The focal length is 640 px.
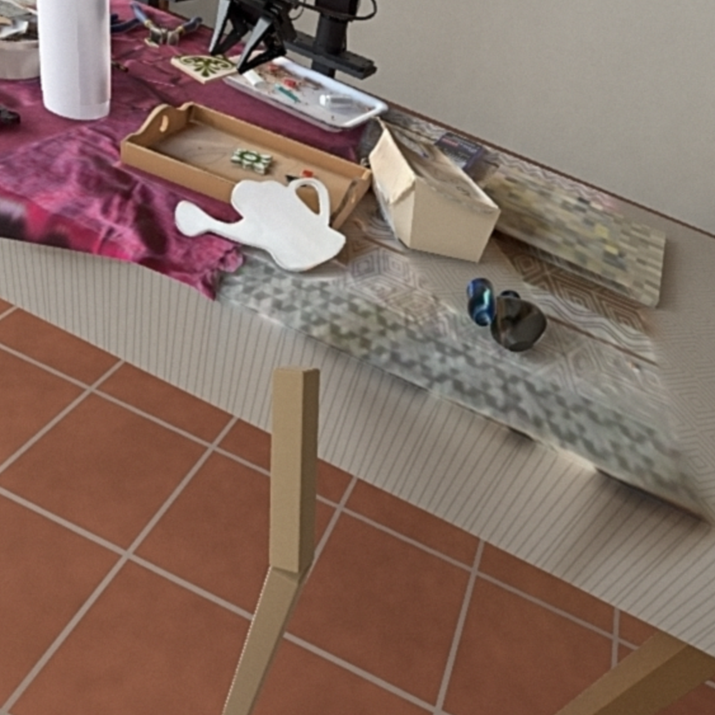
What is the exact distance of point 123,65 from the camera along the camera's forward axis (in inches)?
41.72

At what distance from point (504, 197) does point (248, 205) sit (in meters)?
0.447

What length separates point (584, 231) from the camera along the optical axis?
1.018m

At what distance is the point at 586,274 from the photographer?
0.926 meters

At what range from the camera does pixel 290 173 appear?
3.046 ft

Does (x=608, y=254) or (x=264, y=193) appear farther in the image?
(x=608, y=254)

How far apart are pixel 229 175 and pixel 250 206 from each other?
0.110 meters

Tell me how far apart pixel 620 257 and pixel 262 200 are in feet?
1.794

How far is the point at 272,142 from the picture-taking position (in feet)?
3.177

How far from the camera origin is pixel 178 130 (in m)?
0.941

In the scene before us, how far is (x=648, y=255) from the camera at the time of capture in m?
1.011

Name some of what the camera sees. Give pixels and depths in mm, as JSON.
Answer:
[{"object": "wooden tray", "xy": [184, 132], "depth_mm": 940}, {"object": "beige open container", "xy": [441, 220], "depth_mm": 836}, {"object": "mosaic patterned slab", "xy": [560, 230], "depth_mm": 999}]

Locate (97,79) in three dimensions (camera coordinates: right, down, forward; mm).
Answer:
(-351, -377, 878)

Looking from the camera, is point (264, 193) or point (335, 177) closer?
point (264, 193)

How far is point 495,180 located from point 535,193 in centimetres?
6.9

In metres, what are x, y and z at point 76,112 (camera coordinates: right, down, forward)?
(-0.385, -0.337, 0.889)

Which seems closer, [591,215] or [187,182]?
[187,182]

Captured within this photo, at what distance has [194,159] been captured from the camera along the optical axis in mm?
887
